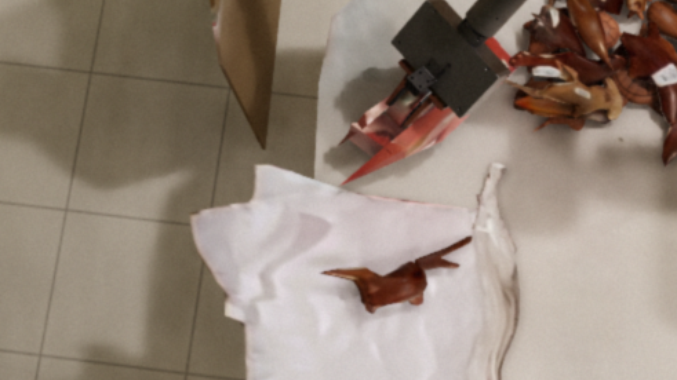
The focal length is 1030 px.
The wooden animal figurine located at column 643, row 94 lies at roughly 1.5 meters from the camera.
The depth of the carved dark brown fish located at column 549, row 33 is 1.5 meters.
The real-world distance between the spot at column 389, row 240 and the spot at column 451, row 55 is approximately 0.3 meters.
